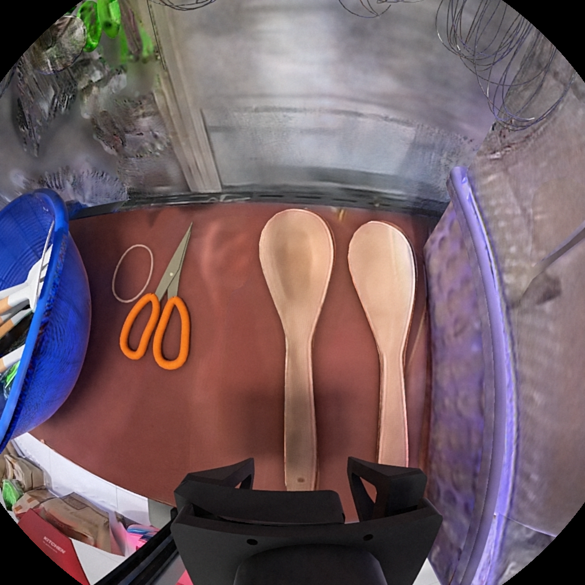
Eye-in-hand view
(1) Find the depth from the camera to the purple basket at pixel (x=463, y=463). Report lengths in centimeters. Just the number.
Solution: 11.9
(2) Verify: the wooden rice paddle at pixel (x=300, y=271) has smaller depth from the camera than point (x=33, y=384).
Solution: No.
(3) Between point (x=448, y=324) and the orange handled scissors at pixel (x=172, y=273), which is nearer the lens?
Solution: point (x=448, y=324)
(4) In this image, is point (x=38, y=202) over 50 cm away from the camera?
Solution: No.
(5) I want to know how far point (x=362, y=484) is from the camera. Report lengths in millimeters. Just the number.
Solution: 127
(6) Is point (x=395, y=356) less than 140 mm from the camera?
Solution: No.
